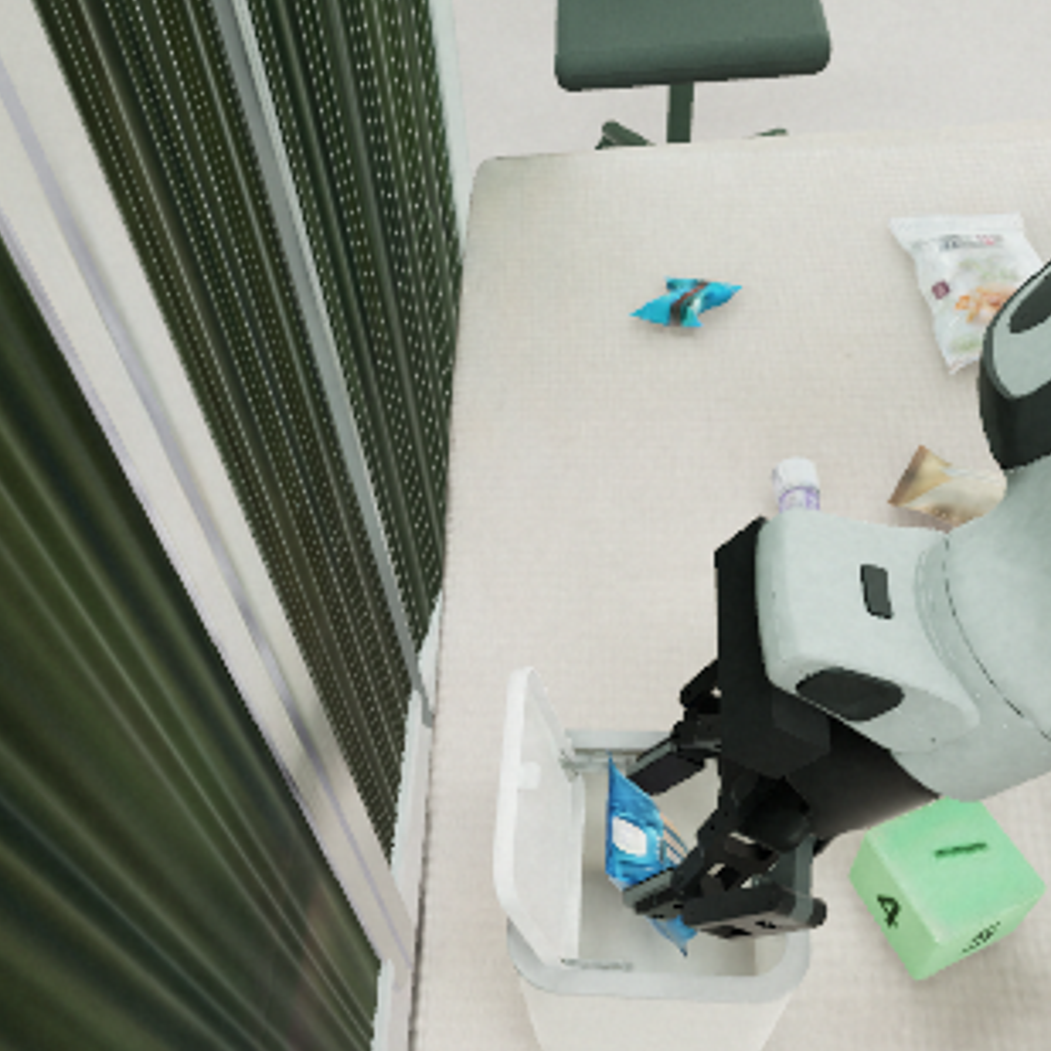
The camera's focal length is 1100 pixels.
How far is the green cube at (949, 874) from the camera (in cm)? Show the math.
Real size ≈ 9.1 cm
Opposite edges: (876, 921), (1009, 836)
Apparent size = √((1009 - 876)² + (921 - 836)²) = 158 px
Distance from the camera = focal length · real size / apparent size = 1100 · 9.1 / 158 = 63.4 cm
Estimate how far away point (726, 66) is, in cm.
174.9
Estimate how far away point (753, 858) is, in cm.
46.8
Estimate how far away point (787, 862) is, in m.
0.43
